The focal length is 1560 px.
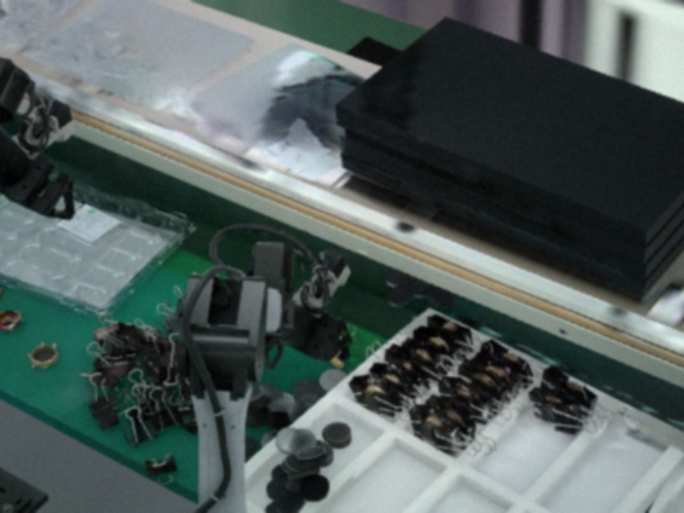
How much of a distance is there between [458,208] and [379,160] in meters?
0.14

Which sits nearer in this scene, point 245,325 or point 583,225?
point 245,325

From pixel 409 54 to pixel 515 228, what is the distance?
1.126 ft

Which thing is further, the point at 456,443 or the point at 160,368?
the point at 160,368

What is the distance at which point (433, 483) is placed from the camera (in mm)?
2057

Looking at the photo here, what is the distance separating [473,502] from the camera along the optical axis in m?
2.06

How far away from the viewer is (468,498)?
2.06m

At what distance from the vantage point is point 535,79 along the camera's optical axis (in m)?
2.21

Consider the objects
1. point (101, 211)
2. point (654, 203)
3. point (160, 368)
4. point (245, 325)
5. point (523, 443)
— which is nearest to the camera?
point (245, 325)

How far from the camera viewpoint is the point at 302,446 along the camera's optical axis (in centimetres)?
210.8

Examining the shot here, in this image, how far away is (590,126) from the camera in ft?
6.94

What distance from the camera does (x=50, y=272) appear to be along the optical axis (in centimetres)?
246.9

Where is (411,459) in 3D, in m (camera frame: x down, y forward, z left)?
(0.277, 2.120, -0.094)

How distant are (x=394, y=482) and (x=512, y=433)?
0.608ft

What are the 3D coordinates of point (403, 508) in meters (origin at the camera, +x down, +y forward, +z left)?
(0.332, 2.055, -0.082)

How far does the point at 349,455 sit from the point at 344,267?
0.866 feet

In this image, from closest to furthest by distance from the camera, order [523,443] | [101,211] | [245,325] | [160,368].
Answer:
[245,325] → [523,443] → [160,368] → [101,211]

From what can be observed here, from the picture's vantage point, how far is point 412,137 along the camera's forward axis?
6.927 ft

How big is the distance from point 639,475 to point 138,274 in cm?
85.3

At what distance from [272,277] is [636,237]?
1.577 ft

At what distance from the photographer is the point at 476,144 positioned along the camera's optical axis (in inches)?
82.31

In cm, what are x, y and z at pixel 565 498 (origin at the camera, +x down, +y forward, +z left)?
(32.0, 205.5, -29.5)

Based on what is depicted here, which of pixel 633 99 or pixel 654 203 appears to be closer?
pixel 654 203
